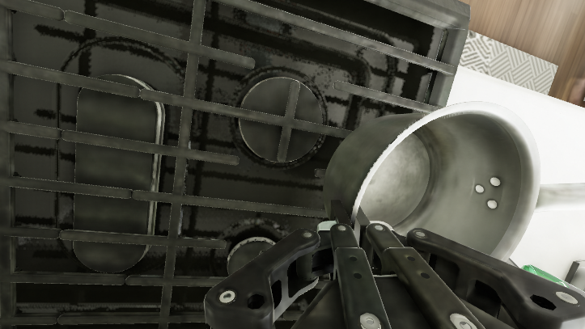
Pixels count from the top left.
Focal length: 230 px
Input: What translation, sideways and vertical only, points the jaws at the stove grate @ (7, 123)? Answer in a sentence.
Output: Aiming the tool tip at the stove grate @ (7, 123) without moving forward requires 28.6 centimetres left and 5.9 centimetres up.
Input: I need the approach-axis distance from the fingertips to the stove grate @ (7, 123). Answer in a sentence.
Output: Depth-wise, along the approach, the stove grate @ (7, 123) lies in front of the fingers by 5.4 centimetres.
